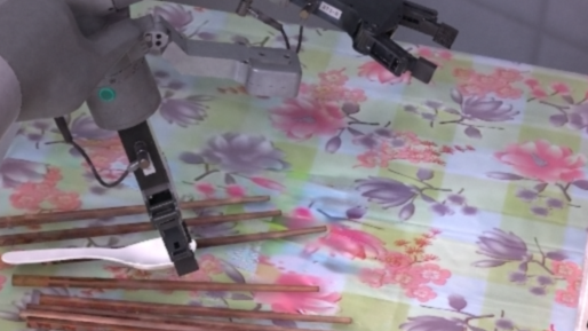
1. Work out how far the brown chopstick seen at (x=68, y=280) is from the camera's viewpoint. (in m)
2.21 m.
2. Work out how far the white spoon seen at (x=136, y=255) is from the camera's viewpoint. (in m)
2.26 m.
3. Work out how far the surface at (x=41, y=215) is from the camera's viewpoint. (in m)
2.30 m.
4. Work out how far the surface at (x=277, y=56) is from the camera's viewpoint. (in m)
2.09 m.
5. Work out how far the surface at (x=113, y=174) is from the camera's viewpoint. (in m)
2.38 m.
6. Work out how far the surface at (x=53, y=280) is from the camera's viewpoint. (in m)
2.21 m.
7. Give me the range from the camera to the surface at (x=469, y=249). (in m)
2.34 m.
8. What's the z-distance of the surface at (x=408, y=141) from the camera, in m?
2.50 m.
